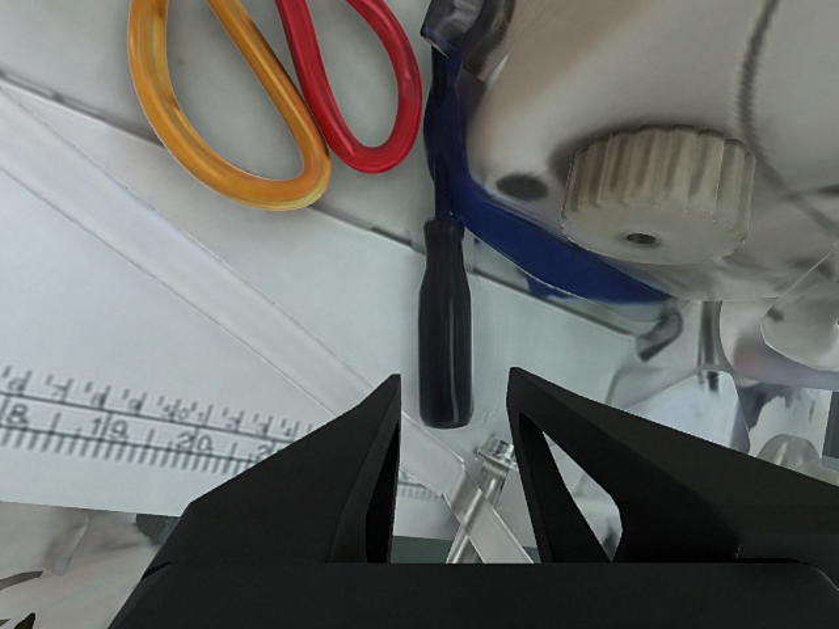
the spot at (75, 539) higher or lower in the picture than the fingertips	lower
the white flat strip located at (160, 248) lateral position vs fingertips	4 inches left
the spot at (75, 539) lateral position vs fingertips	8 inches left
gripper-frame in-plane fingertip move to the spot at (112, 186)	4 inches left and 2 inches up
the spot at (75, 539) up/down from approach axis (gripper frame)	5 inches down
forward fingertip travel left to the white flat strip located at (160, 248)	1 inch
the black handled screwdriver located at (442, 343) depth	6 inches
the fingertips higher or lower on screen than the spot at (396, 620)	higher
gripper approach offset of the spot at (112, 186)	1 inch
